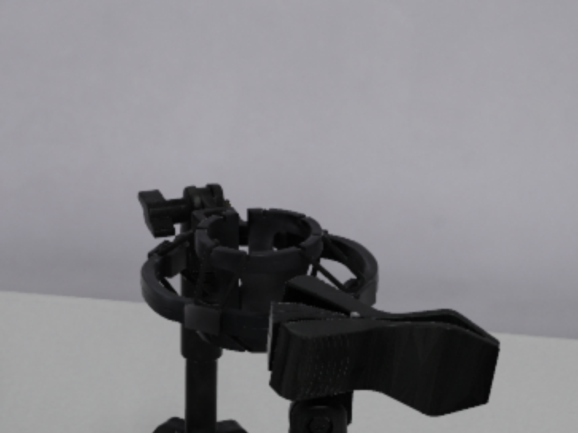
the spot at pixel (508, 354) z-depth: 1.95m.
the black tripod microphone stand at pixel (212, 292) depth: 1.59m.
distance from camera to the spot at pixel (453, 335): 1.36m.
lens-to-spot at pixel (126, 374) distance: 1.92m.
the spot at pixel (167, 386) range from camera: 1.91m.
